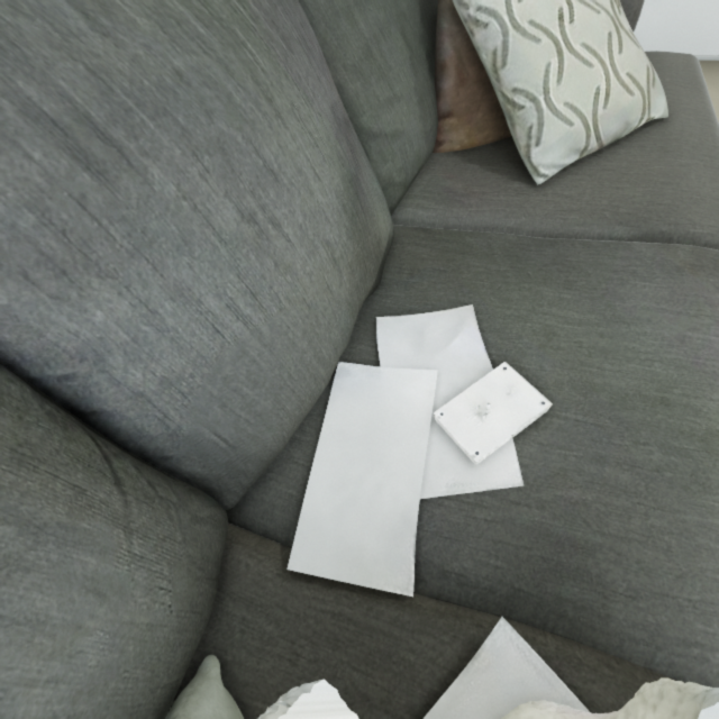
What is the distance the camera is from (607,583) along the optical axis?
0.405 m

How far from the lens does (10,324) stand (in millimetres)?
318

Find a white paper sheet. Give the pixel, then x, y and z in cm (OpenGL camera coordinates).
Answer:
(364, 527), at (0.6, -19.4, -47.7)

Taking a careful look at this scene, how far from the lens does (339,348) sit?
1.851ft

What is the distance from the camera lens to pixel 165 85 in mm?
356

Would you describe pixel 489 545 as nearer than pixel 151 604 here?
No

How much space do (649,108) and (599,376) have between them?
2.087ft

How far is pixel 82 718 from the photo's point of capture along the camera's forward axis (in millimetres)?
280

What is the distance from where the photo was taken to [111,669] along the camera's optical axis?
302 mm

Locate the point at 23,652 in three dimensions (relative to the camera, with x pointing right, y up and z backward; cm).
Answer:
(-20.8, -18.1, -25.6)

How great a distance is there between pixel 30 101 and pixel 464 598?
0.577 meters

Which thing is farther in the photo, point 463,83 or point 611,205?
point 463,83

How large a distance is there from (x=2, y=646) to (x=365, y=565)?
0.310m

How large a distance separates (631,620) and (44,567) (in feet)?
1.617

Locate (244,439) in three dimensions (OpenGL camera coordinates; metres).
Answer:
(-0.126, -0.088, -0.453)

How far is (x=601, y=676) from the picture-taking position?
37.1 centimetres

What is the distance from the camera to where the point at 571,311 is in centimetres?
59.1

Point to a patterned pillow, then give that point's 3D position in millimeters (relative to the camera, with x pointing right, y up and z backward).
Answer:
[530, 61], at (302, 526, -728)

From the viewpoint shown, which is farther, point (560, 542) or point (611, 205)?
point (611, 205)
